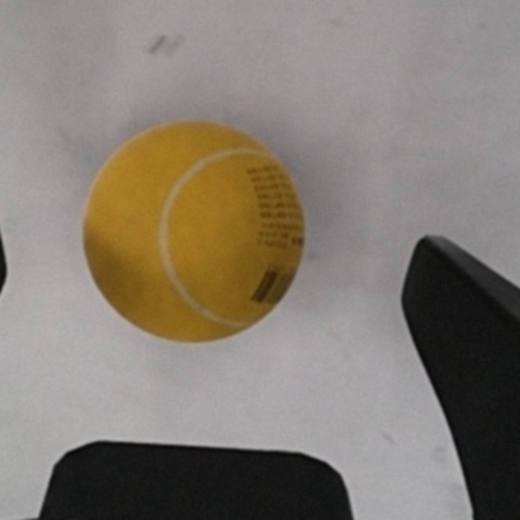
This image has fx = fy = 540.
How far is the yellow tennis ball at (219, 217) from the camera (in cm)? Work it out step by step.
Physical size: about 5.3 cm
Opposite edges: (94, 280), (293, 181)
Apparent size = sqrt((293 - 94)^2 + (280 - 181)^2) = 222 px
Distance from the camera = focal length * physical size / apparent size = 540 * 5.3 / 222 = 12.9 cm
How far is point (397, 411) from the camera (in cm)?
18.5
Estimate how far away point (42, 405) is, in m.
0.185
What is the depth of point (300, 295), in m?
0.179
